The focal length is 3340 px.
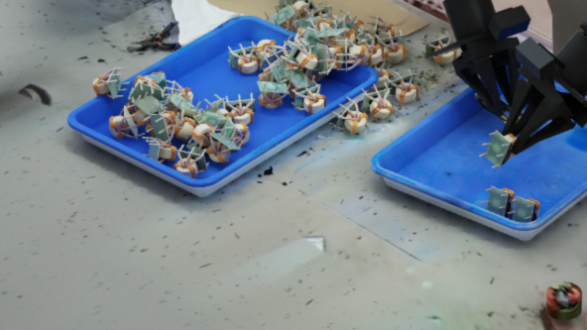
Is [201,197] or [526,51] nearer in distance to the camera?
[526,51]

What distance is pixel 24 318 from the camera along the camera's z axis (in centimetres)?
380.9

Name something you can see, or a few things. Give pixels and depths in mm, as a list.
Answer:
- white cloth (184, 9): 4331 mm

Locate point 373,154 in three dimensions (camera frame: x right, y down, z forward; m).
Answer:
(0.097, -0.013, 4.050)

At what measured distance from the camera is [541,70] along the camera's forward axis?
3724 mm

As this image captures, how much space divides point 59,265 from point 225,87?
0.411 m

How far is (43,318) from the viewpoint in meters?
3.806

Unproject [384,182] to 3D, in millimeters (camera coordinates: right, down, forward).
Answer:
(109, 21, 3996)

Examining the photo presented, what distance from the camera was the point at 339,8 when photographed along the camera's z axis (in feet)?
14.234

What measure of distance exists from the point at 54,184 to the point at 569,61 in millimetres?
667

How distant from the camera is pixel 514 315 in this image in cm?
375.5

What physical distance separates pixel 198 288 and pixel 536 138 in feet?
1.395

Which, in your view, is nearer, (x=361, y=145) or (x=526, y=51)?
(x=526, y=51)

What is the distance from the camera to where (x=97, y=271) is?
3.879 meters

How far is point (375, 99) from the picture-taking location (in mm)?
4104

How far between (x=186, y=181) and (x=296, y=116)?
22.0 cm

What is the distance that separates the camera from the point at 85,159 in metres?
4.080
